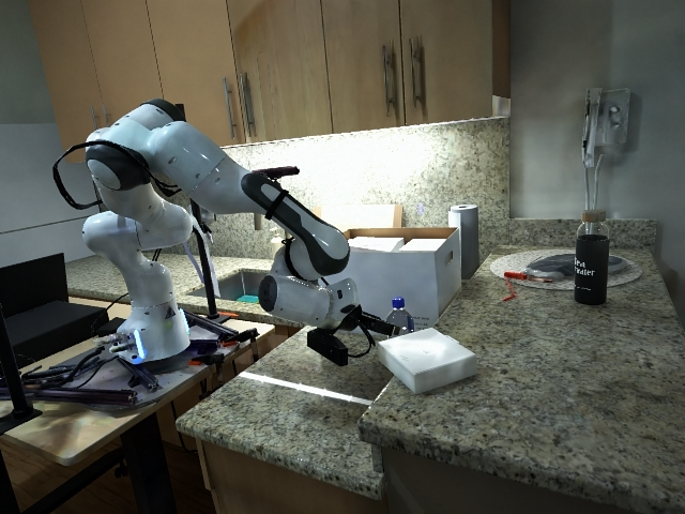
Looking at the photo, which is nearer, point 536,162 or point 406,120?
point 406,120

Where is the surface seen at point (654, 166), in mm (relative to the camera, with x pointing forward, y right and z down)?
(1439, 1020, -296)

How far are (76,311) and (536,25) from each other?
184.7 cm

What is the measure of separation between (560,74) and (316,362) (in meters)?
1.258

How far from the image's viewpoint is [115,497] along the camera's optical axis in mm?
1950

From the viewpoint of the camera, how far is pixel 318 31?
5.053ft

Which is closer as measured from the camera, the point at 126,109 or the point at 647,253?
the point at 647,253

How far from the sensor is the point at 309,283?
3.015 ft

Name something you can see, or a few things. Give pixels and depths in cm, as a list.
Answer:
- black sleeved bottle (585, 295): 107.7 cm
- cabinet door (431, 69): 138.6 cm
- cupboard door (280, 110): 170.2 cm

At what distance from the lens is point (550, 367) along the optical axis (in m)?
0.824

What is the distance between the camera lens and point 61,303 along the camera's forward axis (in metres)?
1.604

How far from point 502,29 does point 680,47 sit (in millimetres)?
523

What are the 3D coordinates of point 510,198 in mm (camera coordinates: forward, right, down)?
(1681, 640, -223)

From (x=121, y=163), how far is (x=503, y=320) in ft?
2.881

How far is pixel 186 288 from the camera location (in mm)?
1971

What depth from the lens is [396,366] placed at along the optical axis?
0.832 metres

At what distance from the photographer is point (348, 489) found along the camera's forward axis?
772 millimetres

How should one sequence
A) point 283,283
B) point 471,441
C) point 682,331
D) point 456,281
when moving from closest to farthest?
point 471,441
point 283,283
point 682,331
point 456,281
